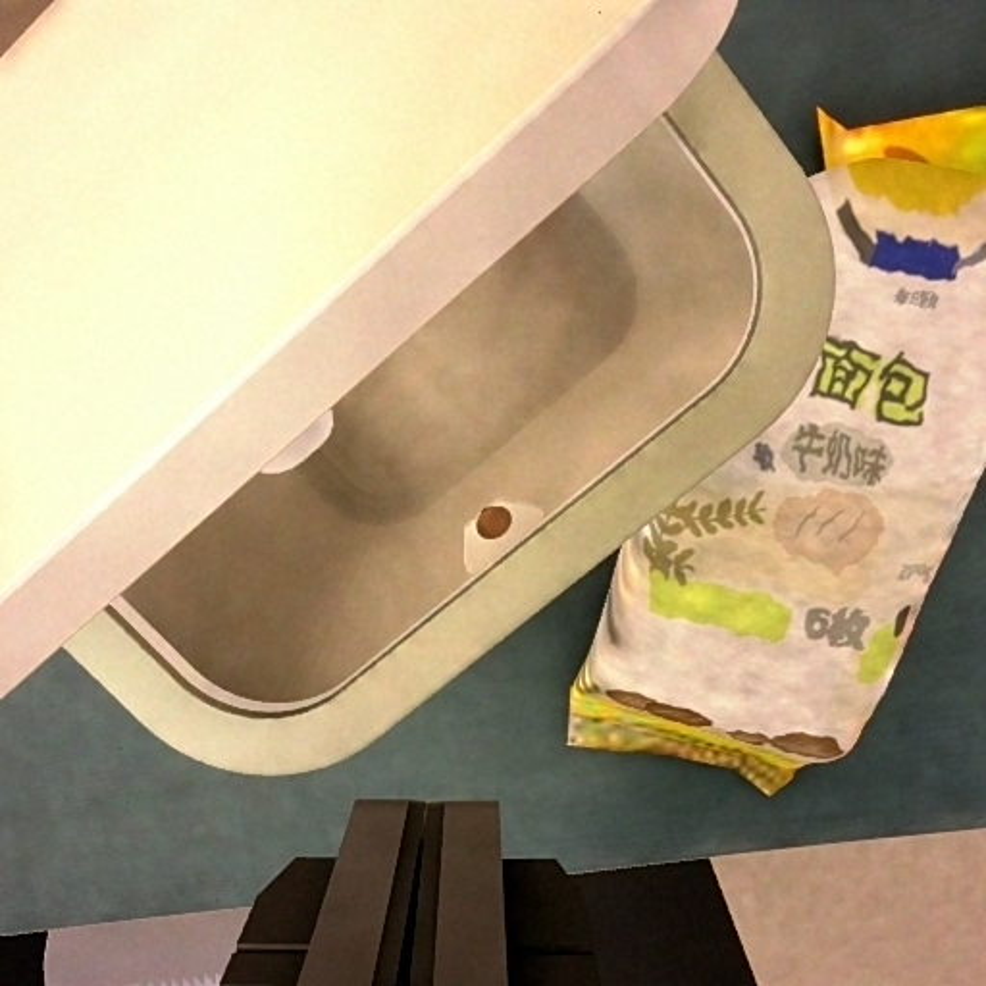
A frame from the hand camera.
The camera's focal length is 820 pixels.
How far to the left or right of where the gripper is pointing is the surface at (830,384)? Round it.
=> Something like 0.11 metres right.
Which horizontal and vertical shift centers the end effector on the surface at (561,372)? Round it.
=> The offset is 0.03 metres right and 0.04 metres up.
Along the gripper's axis, how far is the surface at (561,372) ahead of the jaws? Round it.
=> Roughly 0.21 metres ahead of the tips.
Along the direction of approach, how far does the surface at (830,384) lie ahead of the tips? Round it.
=> Around 0.19 metres to go.
gripper pushed 0.09 metres where it points... still short of the surface at (825,813)?
=> yes
